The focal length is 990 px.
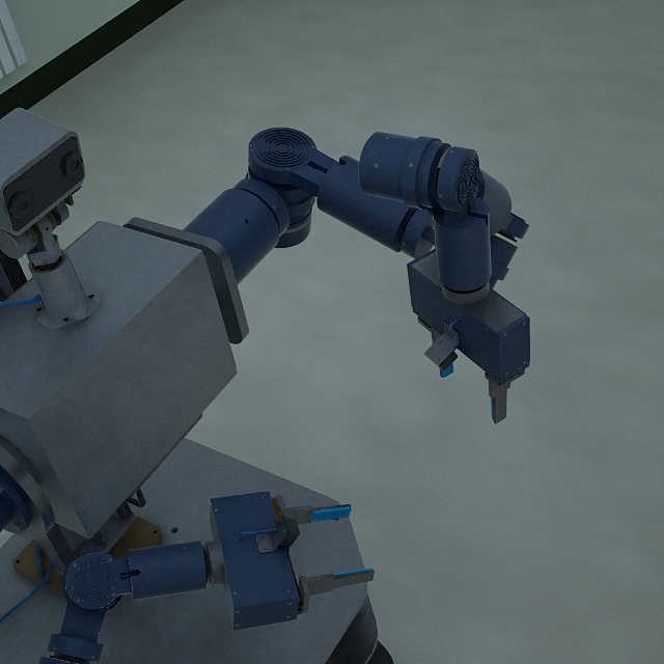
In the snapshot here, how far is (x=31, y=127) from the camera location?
96.7cm

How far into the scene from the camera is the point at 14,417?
3.289 feet

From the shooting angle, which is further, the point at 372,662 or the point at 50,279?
the point at 372,662

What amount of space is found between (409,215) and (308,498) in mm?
583

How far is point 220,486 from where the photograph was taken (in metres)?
1.682

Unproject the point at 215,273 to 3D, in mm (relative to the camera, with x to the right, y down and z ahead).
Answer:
(-143, -72, 1215)

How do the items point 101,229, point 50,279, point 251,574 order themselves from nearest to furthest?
point 50,279, point 251,574, point 101,229

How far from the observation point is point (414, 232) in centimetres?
124.9

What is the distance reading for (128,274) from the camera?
113.9cm

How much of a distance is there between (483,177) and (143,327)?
408 mm

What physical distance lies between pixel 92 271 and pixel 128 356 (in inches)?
5.04

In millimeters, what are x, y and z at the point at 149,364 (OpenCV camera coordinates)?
(-207, 37, 1127)

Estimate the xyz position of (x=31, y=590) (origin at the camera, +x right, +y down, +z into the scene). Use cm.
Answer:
(-47.8, 41.2, 157.7)

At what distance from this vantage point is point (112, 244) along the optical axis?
1188 millimetres

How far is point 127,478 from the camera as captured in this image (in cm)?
114.9

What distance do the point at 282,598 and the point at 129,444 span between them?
24.6cm

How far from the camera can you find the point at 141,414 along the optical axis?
113.9 centimetres

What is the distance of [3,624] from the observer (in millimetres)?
1539

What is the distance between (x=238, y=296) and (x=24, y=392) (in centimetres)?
31.8

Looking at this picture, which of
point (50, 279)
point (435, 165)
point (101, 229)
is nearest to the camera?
point (435, 165)

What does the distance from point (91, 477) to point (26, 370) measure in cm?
14.3

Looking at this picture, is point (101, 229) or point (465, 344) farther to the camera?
point (101, 229)

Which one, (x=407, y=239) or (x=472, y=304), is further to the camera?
(x=407, y=239)
